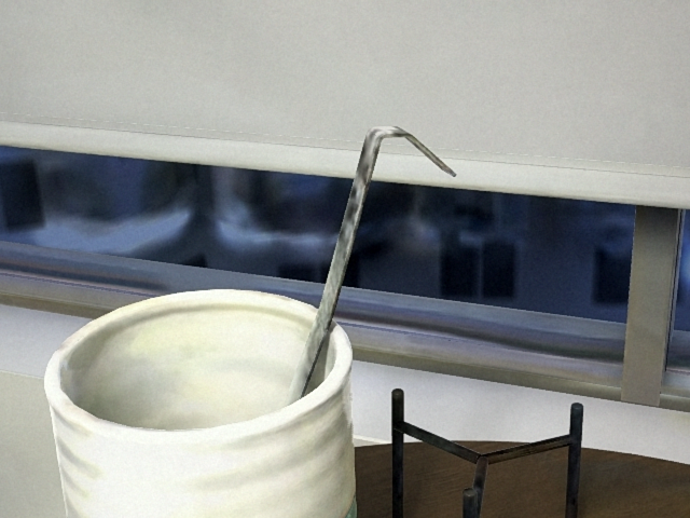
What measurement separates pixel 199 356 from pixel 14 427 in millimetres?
835

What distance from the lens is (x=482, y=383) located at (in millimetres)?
1172

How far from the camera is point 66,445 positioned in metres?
0.423

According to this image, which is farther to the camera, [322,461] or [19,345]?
[19,345]

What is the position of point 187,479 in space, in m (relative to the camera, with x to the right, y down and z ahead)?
(-0.060, 0.084, 0.401)

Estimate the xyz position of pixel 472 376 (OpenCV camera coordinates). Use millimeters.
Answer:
(144, 132, 1181)

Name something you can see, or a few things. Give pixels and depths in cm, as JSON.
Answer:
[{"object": "black wire stand", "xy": [470, 503], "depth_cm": 48.8}, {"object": "bent metal strip", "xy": [344, 239], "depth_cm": 45.8}]

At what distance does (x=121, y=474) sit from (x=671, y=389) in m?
0.832

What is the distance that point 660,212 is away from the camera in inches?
40.53

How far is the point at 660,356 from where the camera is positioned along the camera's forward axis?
42.89 inches

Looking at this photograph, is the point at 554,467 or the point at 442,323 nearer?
the point at 554,467

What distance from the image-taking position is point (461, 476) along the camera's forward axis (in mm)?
689

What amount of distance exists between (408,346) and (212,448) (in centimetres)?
83.3

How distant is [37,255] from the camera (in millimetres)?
1507

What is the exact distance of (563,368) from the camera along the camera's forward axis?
116.1 cm

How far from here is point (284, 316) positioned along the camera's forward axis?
19.61 inches

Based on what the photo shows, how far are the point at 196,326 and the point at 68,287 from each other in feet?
3.088

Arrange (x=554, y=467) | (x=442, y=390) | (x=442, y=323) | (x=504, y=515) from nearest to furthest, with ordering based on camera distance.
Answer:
(x=504, y=515), (x=554, y=467), (x=442, y=390), (x=442, y=323)
